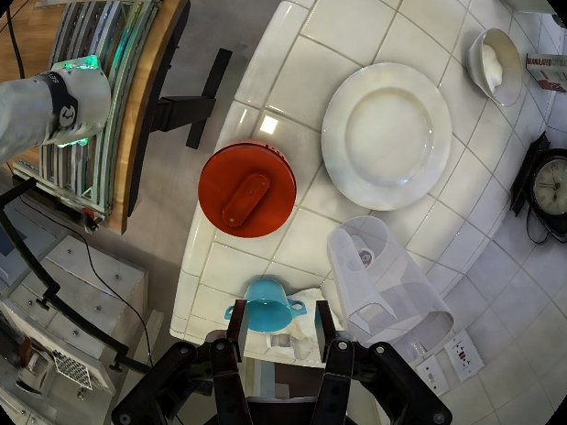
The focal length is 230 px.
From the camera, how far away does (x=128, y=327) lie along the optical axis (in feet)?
4.338

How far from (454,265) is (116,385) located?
2085mm

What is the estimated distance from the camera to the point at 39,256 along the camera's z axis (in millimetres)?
979

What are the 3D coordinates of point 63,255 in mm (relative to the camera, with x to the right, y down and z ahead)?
(-1596, 313, 1151)

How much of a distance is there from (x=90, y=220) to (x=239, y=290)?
0.375 m

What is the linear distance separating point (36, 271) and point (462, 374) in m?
0.997

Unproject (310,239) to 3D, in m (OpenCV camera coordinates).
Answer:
(0.045, 0.044, 0.379)

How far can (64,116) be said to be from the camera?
224mm

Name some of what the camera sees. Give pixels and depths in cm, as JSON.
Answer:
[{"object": "white plate", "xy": [399, 135], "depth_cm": 29.4}, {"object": "white bowl", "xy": [498, 79], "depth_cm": 22.9}, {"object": "clear plastic container", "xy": [419, 320], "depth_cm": 26.6}, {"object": "teal blue cup", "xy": [262, 316], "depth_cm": 41.8}, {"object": "black clock", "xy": [539, 176], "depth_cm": 27.5}]

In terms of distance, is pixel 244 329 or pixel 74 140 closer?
pixel 244 329

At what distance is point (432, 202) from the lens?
35.7 centimetres

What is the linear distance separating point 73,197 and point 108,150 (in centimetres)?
17.9

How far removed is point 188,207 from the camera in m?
1.359

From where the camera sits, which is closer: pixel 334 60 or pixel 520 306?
pixel 334 60

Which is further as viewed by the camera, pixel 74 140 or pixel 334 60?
pixel 74 140

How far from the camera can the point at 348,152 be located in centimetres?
30.0

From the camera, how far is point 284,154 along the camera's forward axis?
1.027 feet

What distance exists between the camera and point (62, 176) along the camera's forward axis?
14.95 inches
